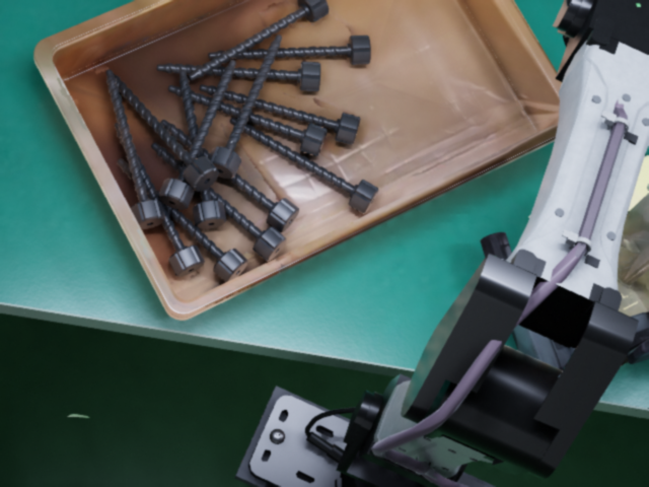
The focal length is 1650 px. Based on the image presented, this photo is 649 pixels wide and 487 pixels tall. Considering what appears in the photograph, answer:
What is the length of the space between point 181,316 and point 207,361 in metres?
0.812

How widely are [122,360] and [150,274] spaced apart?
0.801m

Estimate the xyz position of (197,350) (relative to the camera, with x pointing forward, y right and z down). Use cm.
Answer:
(208.1, -16.1, 13.5)

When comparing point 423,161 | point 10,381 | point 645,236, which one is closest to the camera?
point 645,236

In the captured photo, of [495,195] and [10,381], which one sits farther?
[10,381]

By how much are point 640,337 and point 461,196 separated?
0.197m

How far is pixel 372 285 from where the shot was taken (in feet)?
4.501

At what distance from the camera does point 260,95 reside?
140.2 centimetres

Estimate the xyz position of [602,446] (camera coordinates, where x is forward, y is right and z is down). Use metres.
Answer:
(2.131, 0.360, 0.263)

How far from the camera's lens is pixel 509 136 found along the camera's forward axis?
1.428 metres

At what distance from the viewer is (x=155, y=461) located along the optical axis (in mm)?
2031

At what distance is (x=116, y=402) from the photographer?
204.5cm

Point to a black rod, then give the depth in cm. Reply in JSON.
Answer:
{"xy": [278, 215], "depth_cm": 134.7}

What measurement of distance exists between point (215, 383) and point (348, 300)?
73.7 cm

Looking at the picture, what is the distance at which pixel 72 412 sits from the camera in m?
2.032

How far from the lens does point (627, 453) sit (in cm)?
213.4

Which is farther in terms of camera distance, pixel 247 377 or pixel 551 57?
pixel 247 377

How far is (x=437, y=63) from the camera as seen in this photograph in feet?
4.718
